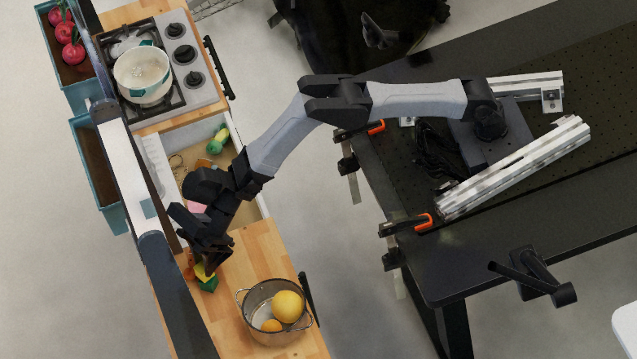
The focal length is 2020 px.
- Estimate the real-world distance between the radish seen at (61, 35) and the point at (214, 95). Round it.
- approximately 36 centimeters
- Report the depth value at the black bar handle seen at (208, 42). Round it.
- approximately 460 centimeters
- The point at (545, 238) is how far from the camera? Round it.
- approximately 389 centimeters
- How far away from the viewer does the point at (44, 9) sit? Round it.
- approximately 444 centimeters
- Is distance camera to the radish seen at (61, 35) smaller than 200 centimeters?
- nope
